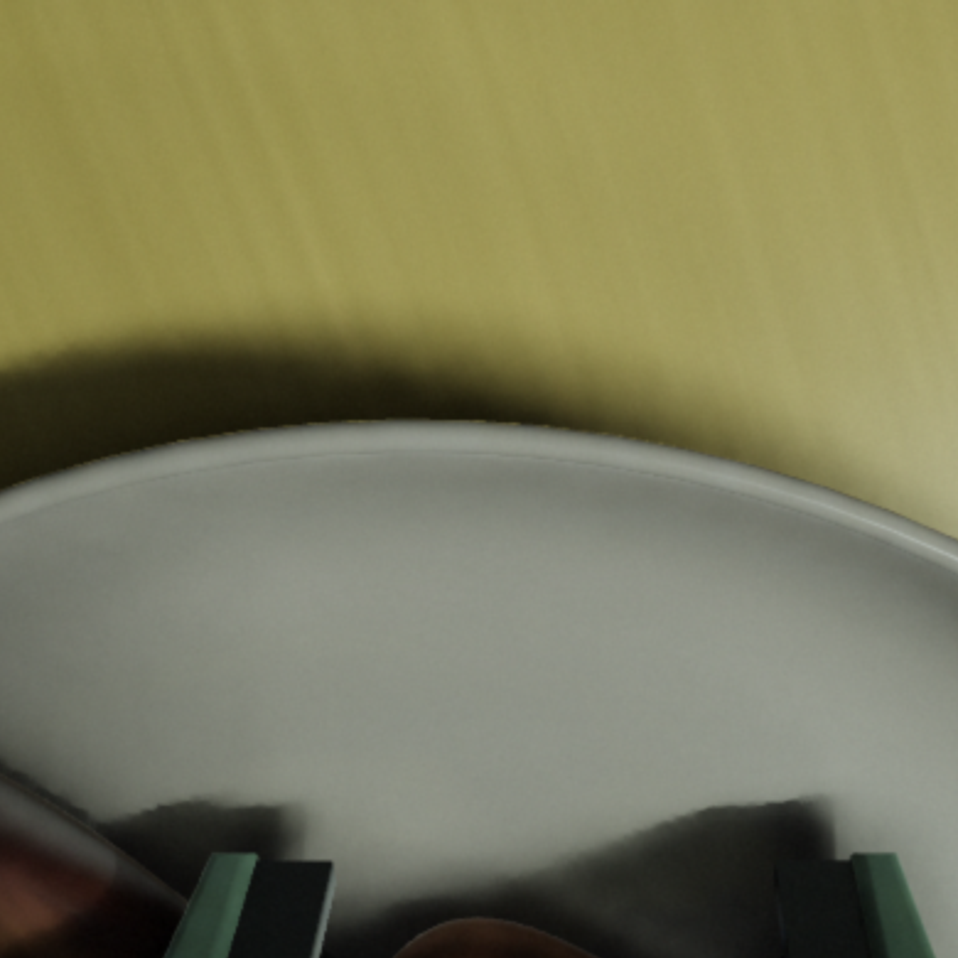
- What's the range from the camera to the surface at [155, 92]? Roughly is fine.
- around 0.13m
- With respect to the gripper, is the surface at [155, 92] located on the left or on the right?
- left
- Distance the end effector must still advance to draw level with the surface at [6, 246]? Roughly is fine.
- around 0.04m
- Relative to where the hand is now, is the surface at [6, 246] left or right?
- left
